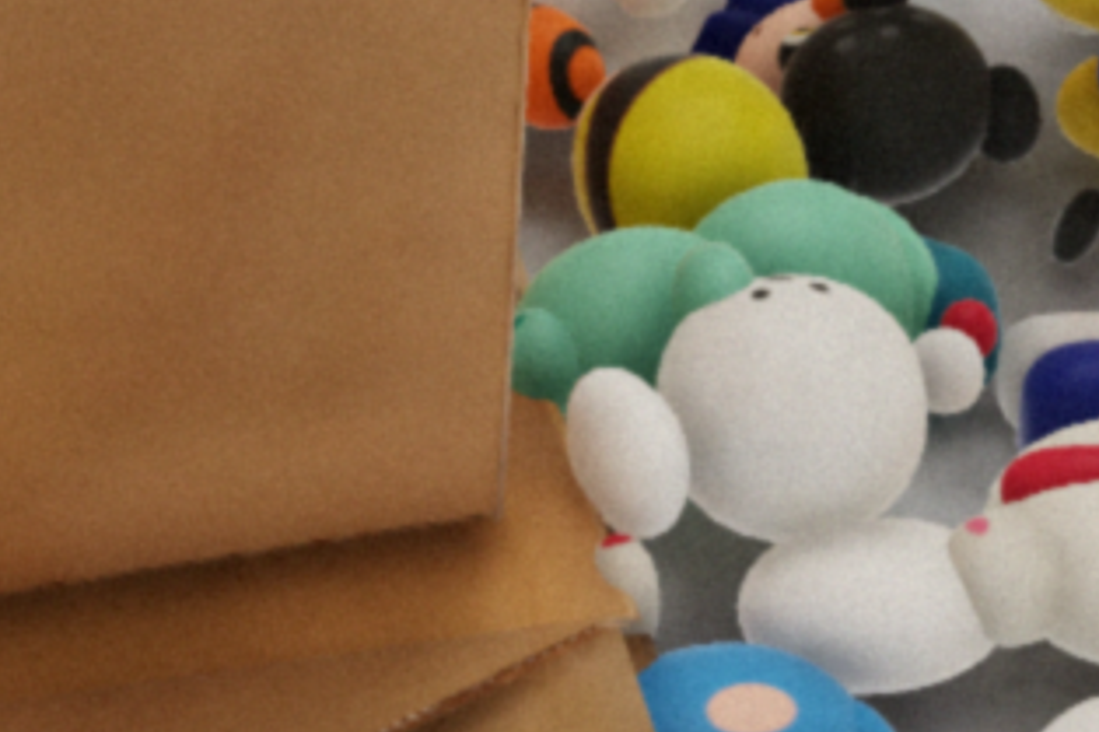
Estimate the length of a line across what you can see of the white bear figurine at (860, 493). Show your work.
Real size ≈ 4.9 cm
Edge pixels: (778, 277), (933, 682)
Apparent size = √((933 − 778)² + (682 − 277)²) = 434 px
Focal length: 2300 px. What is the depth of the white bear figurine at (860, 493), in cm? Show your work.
Distance from the camera = focal length × real size ÷ apparent size = 2300 × 4.9 ÷ 434 = 26.0 cm
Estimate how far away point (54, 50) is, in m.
0.212
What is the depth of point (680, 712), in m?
0.245
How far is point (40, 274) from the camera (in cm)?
22.7
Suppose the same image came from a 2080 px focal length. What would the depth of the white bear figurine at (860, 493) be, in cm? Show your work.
Distance from the camera = focal length × real size ÷ apparent size = 2080 × 4.9 ÷ 434 = 23.5 cm
